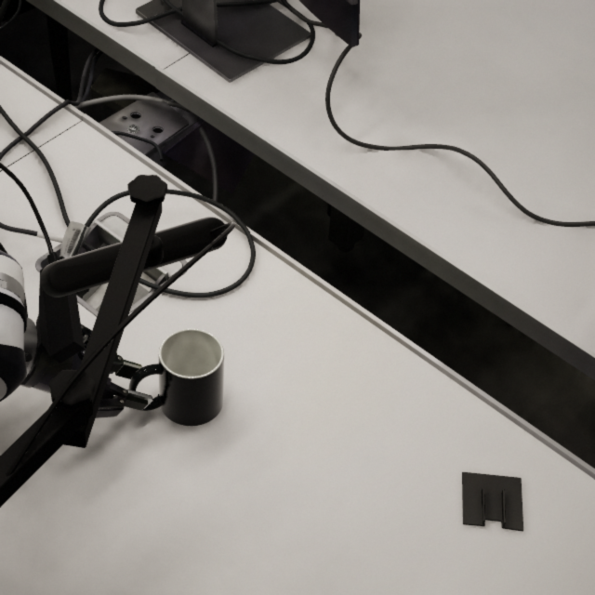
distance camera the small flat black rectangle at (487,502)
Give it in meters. The image puts the small flat black rectangle at (487,502) at a depth of 1.86 metres.
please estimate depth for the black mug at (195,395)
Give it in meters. The depth of the black mug at (195,395) is 1.88 metres.
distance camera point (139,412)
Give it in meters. The z-distance from the camera to point (139,412) is 1.93 metres.
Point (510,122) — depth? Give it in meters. Point (510,122) has a depth from the camera of 2.35 metres.
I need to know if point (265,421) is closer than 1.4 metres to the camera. no
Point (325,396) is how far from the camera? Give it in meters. Relative to the camera, point (325,396) sits at a depth of 1.97 metres.
